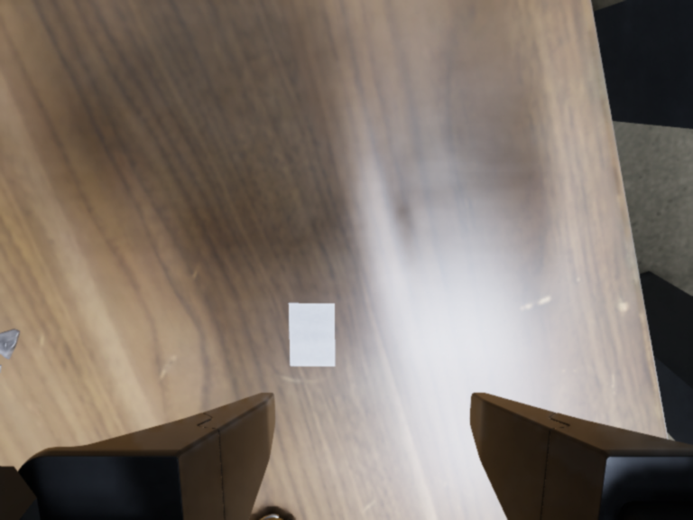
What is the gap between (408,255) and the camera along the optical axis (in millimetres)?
234

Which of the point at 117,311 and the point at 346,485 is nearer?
the point at 117,311

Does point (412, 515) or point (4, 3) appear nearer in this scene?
point (4, 3)

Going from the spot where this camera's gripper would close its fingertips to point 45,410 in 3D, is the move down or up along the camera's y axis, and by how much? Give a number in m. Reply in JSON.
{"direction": "down", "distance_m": 0.023}

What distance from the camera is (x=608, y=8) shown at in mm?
683

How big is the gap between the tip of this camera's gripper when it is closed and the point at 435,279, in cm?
7.8

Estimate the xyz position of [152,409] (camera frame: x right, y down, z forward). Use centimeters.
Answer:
(-8.5, 6.5, 25.4)

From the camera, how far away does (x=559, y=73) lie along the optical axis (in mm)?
214

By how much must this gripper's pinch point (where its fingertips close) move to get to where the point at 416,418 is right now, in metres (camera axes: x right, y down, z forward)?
(0.023, 0.026, 0.080)

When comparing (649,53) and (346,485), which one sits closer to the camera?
(346,485)

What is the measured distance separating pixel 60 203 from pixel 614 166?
0.217m

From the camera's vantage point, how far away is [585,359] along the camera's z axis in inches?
9.67

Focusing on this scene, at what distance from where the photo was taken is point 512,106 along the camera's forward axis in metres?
0.218

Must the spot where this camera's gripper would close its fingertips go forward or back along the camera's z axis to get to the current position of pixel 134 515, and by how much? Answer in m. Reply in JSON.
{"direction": "back", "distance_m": 0.072}

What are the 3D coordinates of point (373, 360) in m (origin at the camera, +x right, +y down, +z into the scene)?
(0.011, 0.043, 0.247)

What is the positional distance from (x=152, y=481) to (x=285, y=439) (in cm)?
16.3

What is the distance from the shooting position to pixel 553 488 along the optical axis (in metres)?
0.118

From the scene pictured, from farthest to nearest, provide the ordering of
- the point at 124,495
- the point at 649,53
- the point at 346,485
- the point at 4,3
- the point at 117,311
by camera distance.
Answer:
1. the point at 649,53
2. the point at 346,485
3. the point at 117,311
4. the point at 4,3
5. the point at 124,495

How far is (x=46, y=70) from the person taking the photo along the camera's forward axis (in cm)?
21.5

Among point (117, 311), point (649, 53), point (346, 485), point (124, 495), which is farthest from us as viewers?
point (649, 53)

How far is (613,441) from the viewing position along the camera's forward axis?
0.108 meters

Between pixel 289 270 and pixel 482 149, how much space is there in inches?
3.53

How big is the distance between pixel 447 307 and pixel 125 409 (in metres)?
0.146

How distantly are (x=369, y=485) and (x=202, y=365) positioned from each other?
0.093 m

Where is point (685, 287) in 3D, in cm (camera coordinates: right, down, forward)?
(67.4, 5.5, 115.2)

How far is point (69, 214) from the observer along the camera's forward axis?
0.230m

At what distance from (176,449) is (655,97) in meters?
0.686
